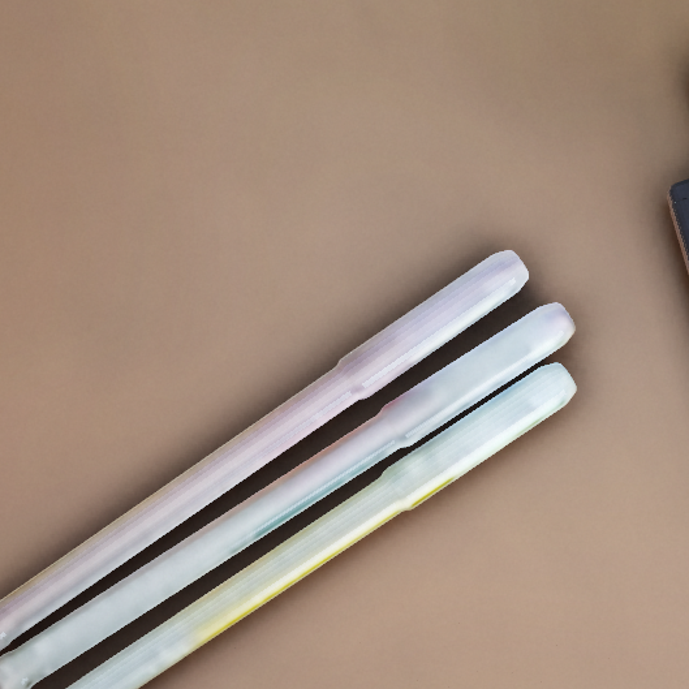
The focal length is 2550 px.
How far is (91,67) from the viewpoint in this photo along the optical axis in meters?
0.577

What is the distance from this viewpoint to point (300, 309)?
0.566 metres

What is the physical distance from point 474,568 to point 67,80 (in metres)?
0.143

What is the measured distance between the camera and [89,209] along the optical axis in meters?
0.572

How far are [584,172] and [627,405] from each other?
53 mm

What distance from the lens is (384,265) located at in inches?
22.31

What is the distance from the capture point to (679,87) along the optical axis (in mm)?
568

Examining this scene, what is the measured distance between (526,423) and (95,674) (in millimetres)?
106

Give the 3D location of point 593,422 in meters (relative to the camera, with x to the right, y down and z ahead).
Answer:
(0.055, 0.017, 0.559)

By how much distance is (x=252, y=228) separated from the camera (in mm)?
569

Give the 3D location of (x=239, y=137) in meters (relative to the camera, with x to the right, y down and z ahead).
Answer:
(-0.024, -0.046, 0.573)

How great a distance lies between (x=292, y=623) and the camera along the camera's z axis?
0.557 m

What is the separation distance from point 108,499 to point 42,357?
3.5cm

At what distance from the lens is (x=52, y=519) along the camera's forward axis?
22.16 inches
